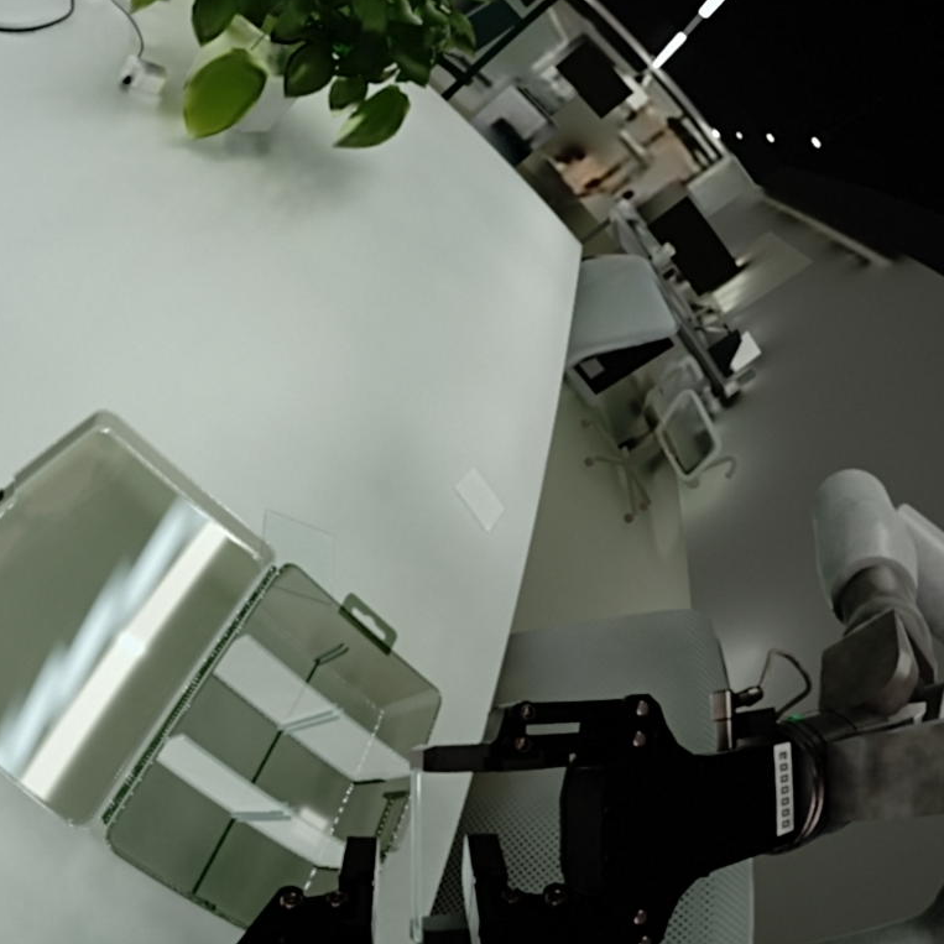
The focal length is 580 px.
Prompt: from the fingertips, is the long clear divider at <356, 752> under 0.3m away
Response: Yes

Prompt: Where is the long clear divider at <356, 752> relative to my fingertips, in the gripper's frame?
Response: 0.029m left, 0.040m down and 0.131m forward

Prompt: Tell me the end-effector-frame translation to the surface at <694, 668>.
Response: 0.203m right, 0.044m down and 0.235m forward

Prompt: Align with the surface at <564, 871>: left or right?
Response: Right

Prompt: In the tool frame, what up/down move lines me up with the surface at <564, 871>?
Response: 0.031m down

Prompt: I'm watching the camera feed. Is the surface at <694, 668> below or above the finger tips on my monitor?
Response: Above

